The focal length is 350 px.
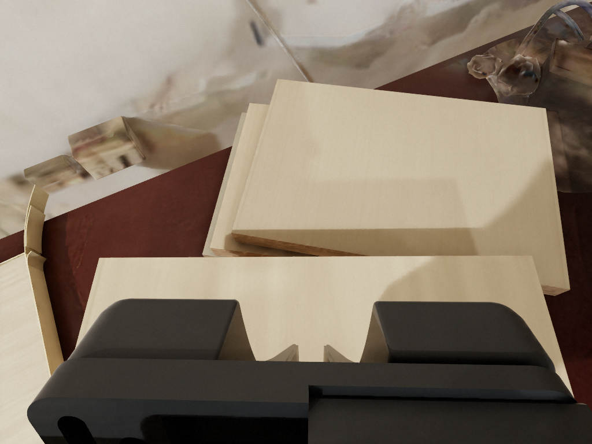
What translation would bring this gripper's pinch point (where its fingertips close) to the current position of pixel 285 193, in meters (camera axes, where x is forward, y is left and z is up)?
(0.161, 0.016, 0.083)

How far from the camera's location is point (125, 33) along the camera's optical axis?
0.610m

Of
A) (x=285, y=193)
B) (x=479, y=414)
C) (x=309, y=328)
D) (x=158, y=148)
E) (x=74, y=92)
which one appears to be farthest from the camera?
(x=158, y=148)

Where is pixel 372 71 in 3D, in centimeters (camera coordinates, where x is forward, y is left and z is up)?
(98.3, -21.1, 41.6)

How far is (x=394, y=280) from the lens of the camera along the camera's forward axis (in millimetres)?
219

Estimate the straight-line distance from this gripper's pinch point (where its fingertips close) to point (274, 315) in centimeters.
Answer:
5.9

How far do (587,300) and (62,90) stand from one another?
81.8cm

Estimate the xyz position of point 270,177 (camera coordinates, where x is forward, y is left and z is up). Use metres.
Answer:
(0.326, 0.023, 0.041)

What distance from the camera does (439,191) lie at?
312 millimetres

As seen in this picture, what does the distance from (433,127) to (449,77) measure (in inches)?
6.09

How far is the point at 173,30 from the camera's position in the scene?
0.645 metres

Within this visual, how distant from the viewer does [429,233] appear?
0.968ft

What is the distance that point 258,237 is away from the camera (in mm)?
300

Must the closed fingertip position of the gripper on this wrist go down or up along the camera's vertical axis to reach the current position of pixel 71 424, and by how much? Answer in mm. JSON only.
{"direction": "up", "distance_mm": 33}

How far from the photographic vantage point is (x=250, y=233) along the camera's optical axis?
0.302m

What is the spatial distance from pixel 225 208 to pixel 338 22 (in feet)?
2.143

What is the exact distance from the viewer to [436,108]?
35.3 cm

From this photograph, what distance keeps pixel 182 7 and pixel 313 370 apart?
2.385ft

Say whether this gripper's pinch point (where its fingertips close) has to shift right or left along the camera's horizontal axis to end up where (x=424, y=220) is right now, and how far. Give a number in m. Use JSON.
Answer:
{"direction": "right", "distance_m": 0.102}

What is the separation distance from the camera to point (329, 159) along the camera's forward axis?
33.2 cm

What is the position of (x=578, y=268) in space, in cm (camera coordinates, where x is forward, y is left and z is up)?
(33.7, -26.9, -4.4)

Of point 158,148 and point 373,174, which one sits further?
point 158,148

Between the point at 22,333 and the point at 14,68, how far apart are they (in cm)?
48.8

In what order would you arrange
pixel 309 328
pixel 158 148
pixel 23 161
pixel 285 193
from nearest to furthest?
pixel 309 328 < pixel 285 193 < pixel 23 161 < pixel 158 148

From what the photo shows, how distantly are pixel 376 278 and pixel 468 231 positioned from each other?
0.402 ft

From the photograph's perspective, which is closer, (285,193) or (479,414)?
(479,414)

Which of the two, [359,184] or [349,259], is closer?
[349,259]
